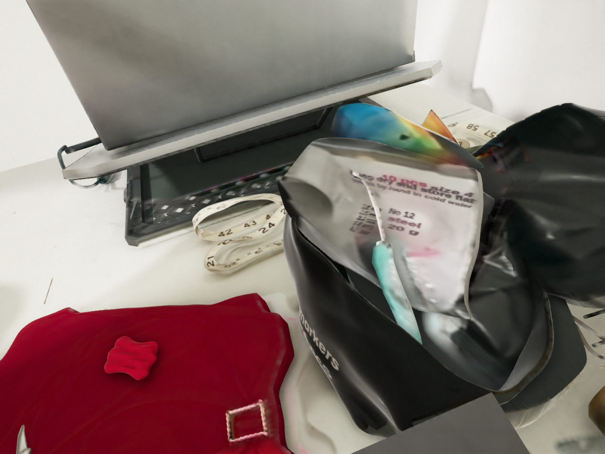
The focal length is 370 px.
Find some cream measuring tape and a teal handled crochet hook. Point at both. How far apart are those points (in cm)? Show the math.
Cream measuring tape: at (279, 214), depth ≈ 36.1 cm
Teal handled crochet hook: at (404, 314), depth ≈ 17.4 cm
Offset in the image plane ≈ 8.9 cm
Depth offset = 36.1 - 17.4 = 18.7 cm
Straight-line distance = √(offset in the image plane² + depth offset²) = √(8.9² + 18.7²) = 20.7 cm
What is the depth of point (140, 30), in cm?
30.8
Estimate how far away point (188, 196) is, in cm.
43.0
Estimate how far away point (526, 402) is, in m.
0.156
